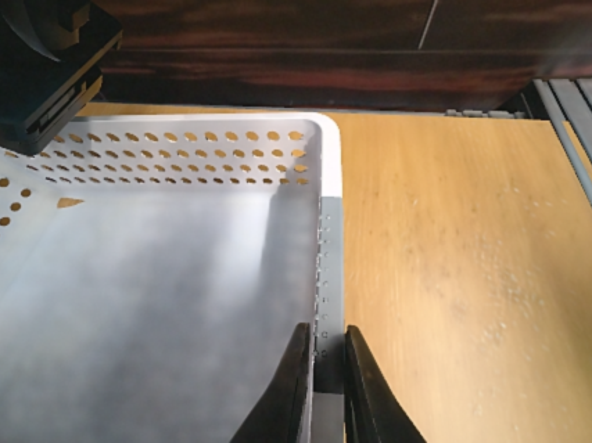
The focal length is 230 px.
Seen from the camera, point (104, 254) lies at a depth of 0.212 m.
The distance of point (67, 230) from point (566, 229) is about 0.440 m.
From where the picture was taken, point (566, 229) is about 0.173 m away.
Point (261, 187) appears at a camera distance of 0.208 m.
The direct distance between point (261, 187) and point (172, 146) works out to 0.073 m.
